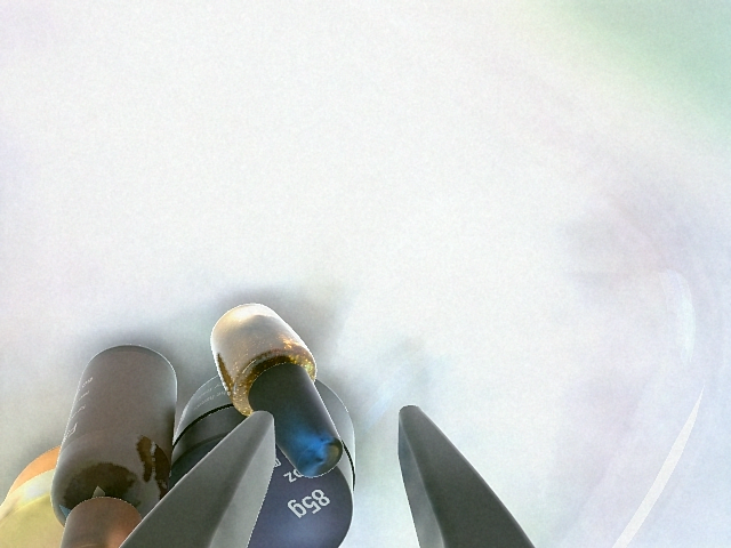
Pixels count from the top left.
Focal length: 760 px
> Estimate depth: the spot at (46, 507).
28 cm
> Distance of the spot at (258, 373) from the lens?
26 cm
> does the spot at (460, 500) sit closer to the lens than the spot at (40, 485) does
yes
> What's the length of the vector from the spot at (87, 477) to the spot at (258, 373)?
6 cm
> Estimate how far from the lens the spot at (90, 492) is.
24 cm
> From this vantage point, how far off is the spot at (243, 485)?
16 cm
